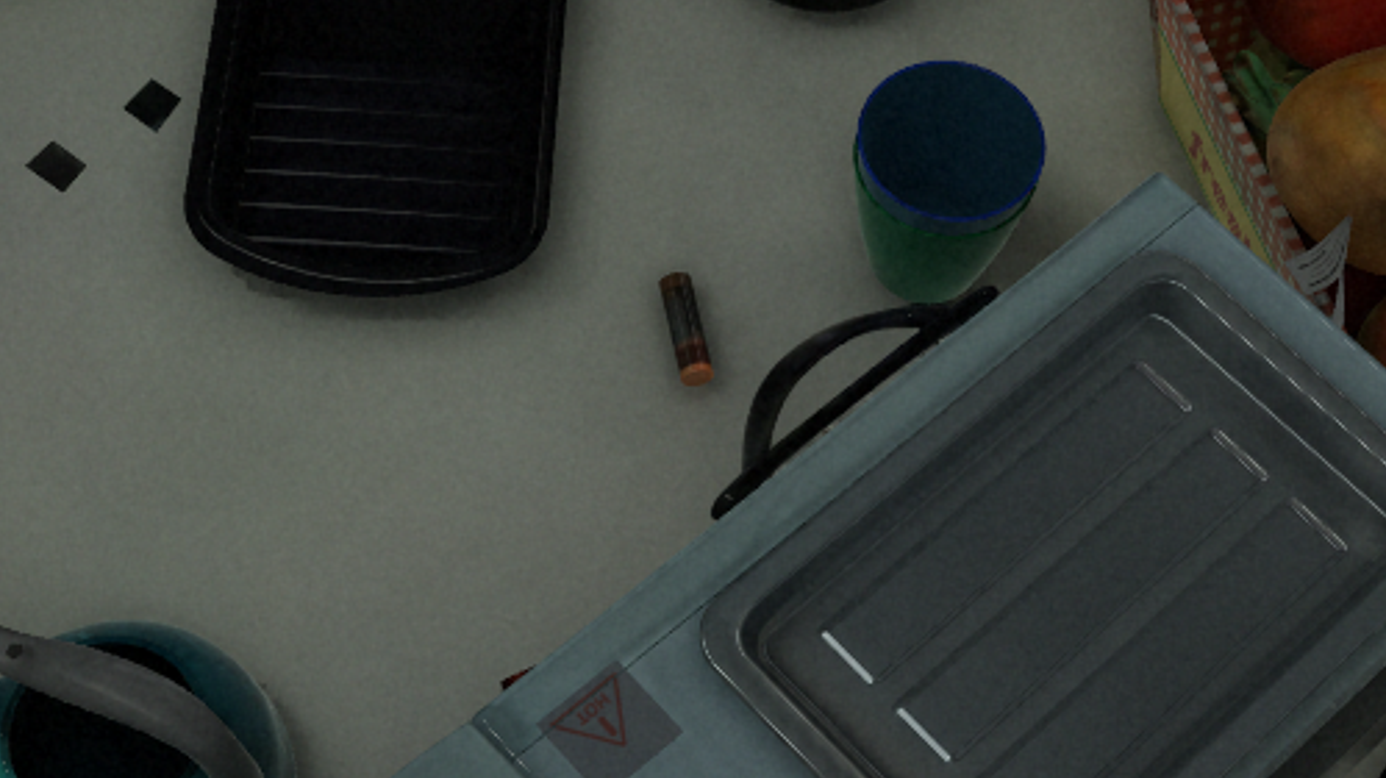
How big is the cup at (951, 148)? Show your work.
Actual span ≈ 7.9 cm
Opposite edges: (858, 148), (1047, 148)
Span in the image = 1047 - 858 = 189 px
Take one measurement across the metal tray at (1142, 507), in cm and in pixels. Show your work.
Actual span ≈ 15.0 cm
Opposite edges: (930, 419), (1247, 752)
Span in the image = √((1247 - 930)² + (752 - 419)²) = 460 px
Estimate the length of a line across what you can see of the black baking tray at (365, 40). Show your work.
Actual span ≈ 15.4 cm
Opposite edges: (208, 41), (560, 71)
Span in the image = √((560 - 208)² + (71 - 41)²) = 353 px
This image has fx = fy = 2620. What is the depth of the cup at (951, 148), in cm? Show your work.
Depth = focal length · actual span / span in the image = 2620 · 7.9 / 189 = 109.5 cm
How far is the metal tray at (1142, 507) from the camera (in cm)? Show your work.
Depth = focal length · actual span / span in the image = 2620 · 15.0 / 460 = 85.4 cm
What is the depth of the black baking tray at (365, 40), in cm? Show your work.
Depth = focal length · actual span / span in the image = 2620 · 15.4 / 353 = 114.3 cm
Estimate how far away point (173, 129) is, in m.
1.158
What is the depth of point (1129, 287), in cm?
90.5
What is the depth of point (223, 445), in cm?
108.2
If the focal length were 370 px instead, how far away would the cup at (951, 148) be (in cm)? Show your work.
Depth = focal length · actual span / span in the image = 370 · 7.9 / 189 = 15.5 cm
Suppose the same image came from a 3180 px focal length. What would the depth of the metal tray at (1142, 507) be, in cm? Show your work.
Depth = focal length · actual span / span in the image = 3180 · 15.0 / 460 = 103.7 cm
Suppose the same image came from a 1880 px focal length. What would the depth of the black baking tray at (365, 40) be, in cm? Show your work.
Depth = focal length · actual span / span in the image = 1880 · 15.4 / 353 = 82.0 cm
